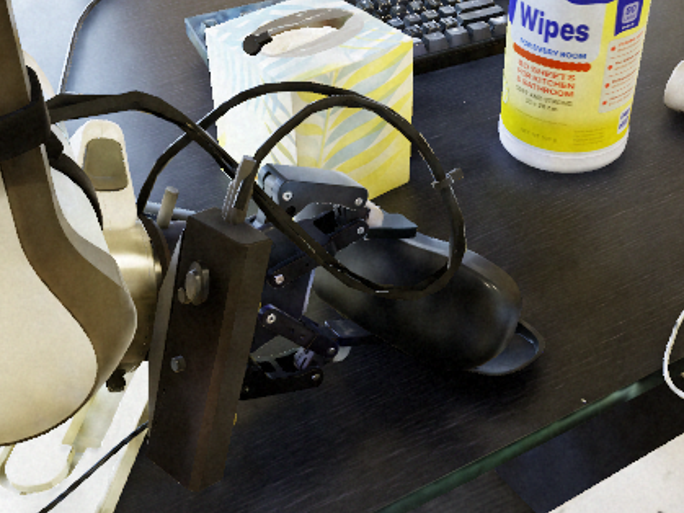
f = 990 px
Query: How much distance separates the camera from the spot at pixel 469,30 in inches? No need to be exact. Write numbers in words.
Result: thirty-seven inches
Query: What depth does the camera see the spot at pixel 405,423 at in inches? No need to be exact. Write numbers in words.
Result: twenty-four inches
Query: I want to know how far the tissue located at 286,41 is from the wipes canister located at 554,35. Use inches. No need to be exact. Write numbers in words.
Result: eight inches
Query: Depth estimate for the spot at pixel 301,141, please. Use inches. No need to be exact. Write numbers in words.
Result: twenty-eight inches
